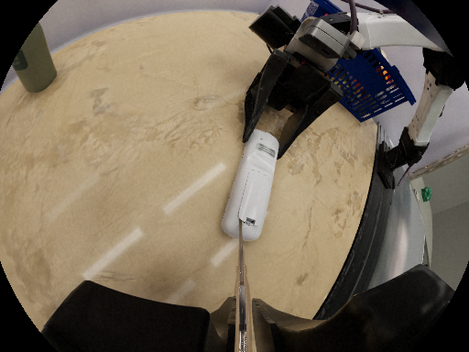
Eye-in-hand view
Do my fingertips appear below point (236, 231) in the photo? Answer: Yes
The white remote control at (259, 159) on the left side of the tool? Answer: No
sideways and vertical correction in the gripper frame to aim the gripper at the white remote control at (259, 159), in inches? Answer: 1.0 in to the right and 3.2 in up
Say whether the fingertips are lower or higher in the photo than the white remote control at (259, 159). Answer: Lower
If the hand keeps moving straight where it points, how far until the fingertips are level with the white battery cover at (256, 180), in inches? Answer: Approximately 4.1 in
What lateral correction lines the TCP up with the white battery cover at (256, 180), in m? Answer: 0.019 m to the right
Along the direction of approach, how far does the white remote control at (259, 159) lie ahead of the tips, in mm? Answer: Approximately 125 mm
